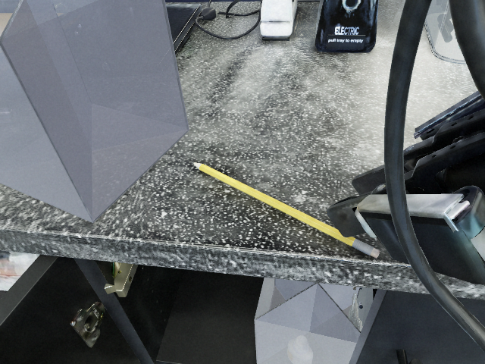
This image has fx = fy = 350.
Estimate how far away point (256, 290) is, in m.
0.67
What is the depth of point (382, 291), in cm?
31.7
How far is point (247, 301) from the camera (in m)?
0.65
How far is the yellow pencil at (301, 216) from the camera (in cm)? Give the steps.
True size ≈ 18.7 cm
Edges: (191, 161), (378, 255)
Size in pixels = √((378 − 191)² + (255 − 161)²) = 209 px
Depth = focal length × true size ÷ size in pixels = 350 × 18.7 ÷ 209 = 31.3 cm
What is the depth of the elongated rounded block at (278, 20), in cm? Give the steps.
True size ≈ 5.2 cm
Edges: (260, 20), (293, 20)
Size in pixels = 293 − 260 = 33 px
Depth = focal length × true size ÷ size in pixels = 350 × 5.2 ÷ 33 = 55.2 cm
